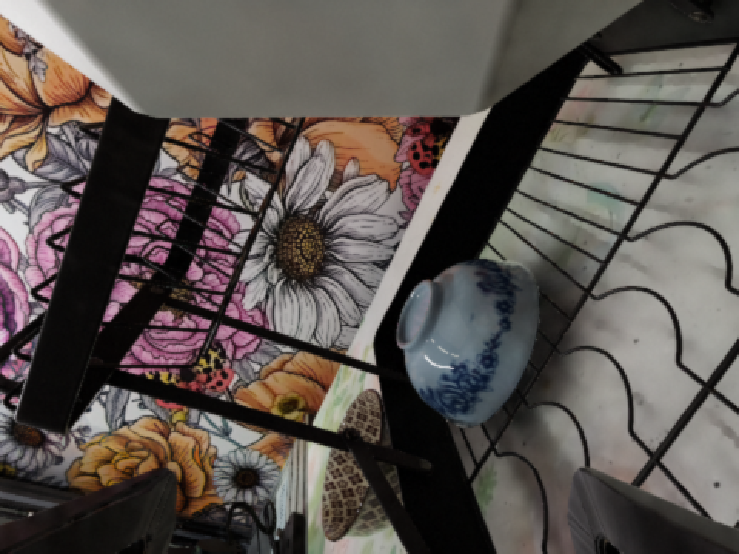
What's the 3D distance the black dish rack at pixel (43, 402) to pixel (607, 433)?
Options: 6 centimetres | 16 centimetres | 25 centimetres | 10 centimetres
25 centimetres
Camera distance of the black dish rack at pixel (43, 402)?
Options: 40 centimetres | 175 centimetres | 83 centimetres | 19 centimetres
19 centimetres
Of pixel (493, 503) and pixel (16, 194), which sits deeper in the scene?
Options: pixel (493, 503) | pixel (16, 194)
pixel (16, 194)
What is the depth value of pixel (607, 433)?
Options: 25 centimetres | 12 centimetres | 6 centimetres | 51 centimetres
25 centimetres
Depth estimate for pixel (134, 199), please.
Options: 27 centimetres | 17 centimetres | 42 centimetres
17 centimetres
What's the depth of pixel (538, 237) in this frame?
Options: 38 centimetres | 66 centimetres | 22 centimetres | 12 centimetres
38 centimetres
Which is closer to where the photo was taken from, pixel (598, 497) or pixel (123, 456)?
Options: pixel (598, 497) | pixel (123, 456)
pixel (598, 497)
